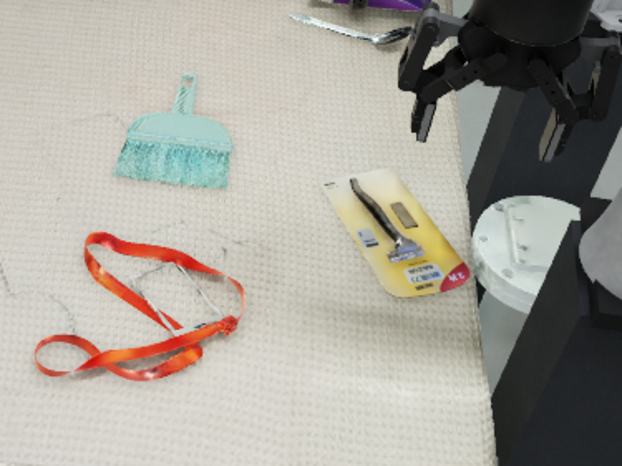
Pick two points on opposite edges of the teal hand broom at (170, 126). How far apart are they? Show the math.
True size ≈ 10.8 cm
Edge pixels: (133, 121), (230, 136)
Apparent size = √((230 - 133)² + (136 - 121)²) = 98 px
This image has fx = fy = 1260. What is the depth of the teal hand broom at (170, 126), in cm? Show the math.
Depth = focal length × true size / apparent size = 1260 × 10.8 / 98 = 138.9 cm
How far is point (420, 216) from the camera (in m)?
1.330
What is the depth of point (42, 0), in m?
1.516
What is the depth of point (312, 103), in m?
1.437
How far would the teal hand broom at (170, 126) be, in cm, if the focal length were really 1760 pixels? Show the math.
Depth = focal length × true size / apparent size = 1760 × 10.8 / 98 = 194.0 cm
